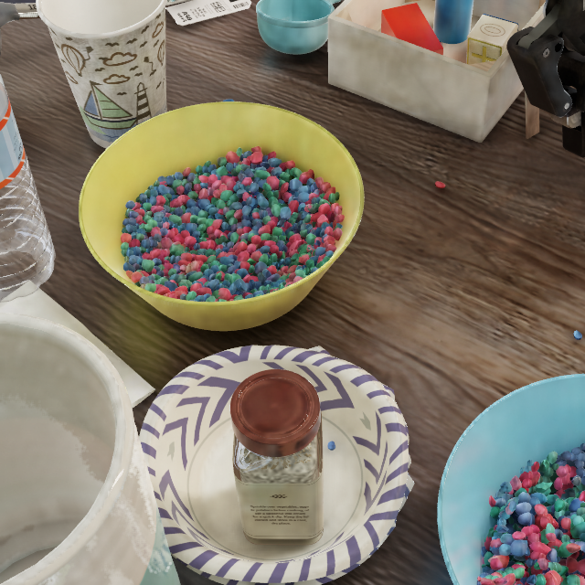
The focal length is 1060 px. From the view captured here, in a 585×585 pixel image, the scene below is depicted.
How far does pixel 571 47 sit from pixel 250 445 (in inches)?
13.44

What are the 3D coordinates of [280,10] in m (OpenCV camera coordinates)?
(-0.010, -0.227, 0.853)

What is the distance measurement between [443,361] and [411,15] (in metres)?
0.302

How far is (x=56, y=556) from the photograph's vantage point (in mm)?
364

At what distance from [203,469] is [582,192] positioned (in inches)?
13.17

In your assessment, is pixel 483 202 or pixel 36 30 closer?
pixel 483 202

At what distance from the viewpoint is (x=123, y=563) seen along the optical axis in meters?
0.408

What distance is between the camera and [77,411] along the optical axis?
46.9cm

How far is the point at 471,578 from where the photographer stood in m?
0.519

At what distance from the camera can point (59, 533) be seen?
568mm

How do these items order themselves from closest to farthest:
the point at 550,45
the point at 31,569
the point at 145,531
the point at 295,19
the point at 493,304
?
the point at 31,569, the point at 145,531, the point at 550,45, the point at 493,304, the point at 295,19

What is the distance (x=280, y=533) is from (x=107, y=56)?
0.337 meters

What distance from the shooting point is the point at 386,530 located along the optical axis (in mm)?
538

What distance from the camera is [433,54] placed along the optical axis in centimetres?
74.1

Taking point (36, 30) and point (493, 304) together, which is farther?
point (36, 30)

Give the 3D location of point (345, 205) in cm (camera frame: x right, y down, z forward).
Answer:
(3.4, -5.5, 66.7)

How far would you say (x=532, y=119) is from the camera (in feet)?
2.513
